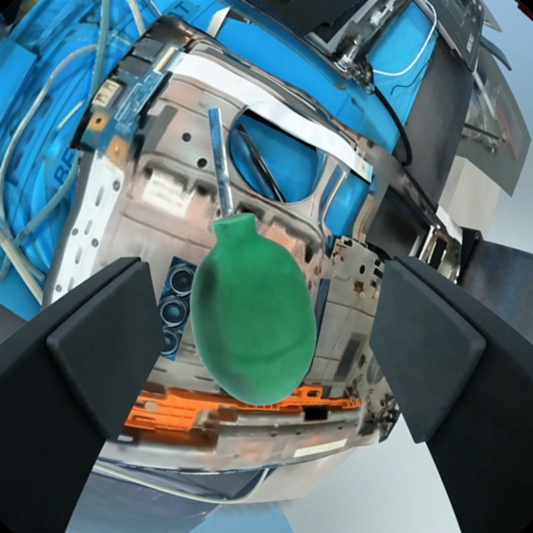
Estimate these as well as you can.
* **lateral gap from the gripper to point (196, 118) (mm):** 33 to the left
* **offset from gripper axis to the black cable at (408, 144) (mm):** 123 to the right / 69 up
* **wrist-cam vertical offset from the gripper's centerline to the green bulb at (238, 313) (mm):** 12 down
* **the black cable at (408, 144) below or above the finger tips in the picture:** above
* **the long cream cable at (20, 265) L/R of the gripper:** left
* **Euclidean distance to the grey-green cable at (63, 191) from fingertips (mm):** 130
